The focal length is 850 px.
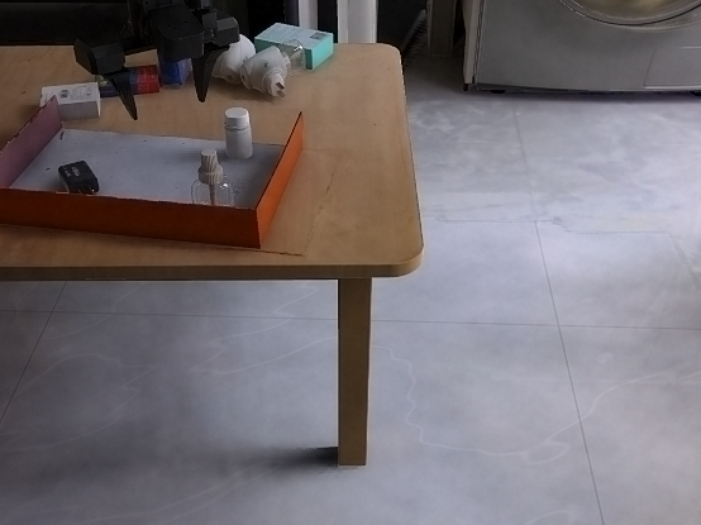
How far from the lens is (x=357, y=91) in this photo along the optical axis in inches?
48.92

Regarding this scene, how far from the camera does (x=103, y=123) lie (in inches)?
45.75

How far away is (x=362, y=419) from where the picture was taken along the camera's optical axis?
1.120 m

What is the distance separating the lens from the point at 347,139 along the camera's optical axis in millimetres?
1126

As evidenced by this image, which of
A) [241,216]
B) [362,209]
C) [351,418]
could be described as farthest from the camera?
[351,418]

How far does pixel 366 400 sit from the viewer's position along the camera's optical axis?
43.26 inches

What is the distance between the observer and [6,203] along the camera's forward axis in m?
0.942

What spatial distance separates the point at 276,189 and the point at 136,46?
9.07 inches

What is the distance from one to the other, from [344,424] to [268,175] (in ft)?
1.131

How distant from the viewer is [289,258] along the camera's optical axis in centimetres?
91.1

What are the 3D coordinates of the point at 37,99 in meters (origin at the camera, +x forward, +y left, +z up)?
(1.221, 0.449, 0.232)

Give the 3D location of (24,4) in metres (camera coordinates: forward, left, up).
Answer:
(2.612, 0.991, 0.780)

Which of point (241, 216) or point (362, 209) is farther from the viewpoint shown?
point (362, 209)

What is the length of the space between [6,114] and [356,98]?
1.598 feet

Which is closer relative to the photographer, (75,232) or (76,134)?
(75,232)

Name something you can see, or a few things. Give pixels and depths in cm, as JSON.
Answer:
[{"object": "cardboard tray", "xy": [27, 179], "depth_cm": 103.9}, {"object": "white plug-in vaporizer", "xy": [272, 71], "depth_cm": 120.7}]

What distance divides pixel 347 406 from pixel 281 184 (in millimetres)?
310

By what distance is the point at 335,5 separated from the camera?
2.243m
